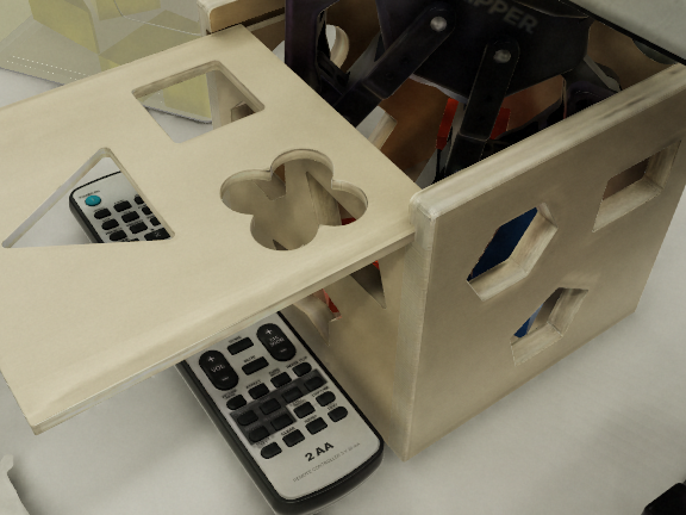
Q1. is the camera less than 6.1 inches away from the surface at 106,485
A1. no

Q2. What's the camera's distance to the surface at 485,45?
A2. approximately 12.3 inches

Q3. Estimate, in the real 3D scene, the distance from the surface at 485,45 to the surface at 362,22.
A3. approximately 3.0 inches

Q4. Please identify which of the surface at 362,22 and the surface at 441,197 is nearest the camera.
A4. the surface at 441,197

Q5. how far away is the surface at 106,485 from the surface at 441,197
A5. approximately 7.4 inches

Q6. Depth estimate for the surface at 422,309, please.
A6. approximately 11.2 inches

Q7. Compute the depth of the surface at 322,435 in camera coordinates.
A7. approximately 13.4 inches

